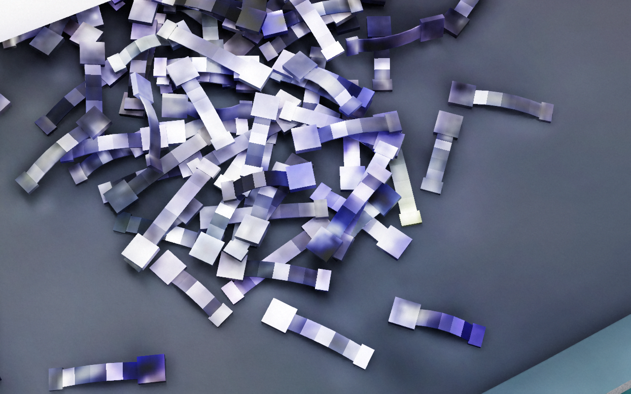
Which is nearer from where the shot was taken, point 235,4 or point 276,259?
point 276,259

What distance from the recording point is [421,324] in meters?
0.272

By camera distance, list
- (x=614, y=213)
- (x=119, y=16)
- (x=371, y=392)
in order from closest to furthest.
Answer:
(x=371, y=392) < (x=614, y=213) < (x=119, y=16)

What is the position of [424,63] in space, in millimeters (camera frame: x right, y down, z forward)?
(33, -40, 306)

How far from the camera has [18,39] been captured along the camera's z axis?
1.004 feet

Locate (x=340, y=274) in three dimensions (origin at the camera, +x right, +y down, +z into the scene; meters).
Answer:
(0.007, 0.021, 0.280)

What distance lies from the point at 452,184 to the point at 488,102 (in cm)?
2.8

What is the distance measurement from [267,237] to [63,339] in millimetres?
61

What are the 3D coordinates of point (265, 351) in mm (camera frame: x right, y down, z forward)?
(-13, 41, 271)

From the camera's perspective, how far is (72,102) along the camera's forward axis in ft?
0.973

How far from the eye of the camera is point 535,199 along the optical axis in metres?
0.289

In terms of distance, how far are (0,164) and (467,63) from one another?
140 millimetres

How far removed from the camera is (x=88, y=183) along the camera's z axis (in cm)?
29.0

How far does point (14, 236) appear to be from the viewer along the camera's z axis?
0.284 meters

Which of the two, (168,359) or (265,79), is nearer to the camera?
(168,359)

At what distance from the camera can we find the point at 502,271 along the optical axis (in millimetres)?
281

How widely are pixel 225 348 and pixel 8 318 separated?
0.194 ft

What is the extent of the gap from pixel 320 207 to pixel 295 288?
0.077 feet

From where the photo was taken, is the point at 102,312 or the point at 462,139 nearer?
the point at 102,312

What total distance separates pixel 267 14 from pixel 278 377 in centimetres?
10.8

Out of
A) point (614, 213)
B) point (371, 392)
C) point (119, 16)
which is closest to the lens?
point (371, 392)

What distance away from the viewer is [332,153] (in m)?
0.294

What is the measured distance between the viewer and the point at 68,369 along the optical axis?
26.7 cm
